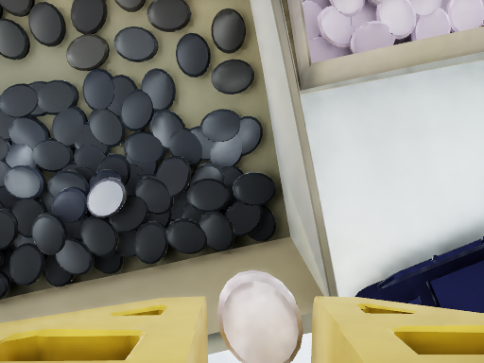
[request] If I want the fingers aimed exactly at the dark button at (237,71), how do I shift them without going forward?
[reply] left by 0.4 cm; up by 1.6 cm
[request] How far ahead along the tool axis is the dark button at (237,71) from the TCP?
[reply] 10.8 cm
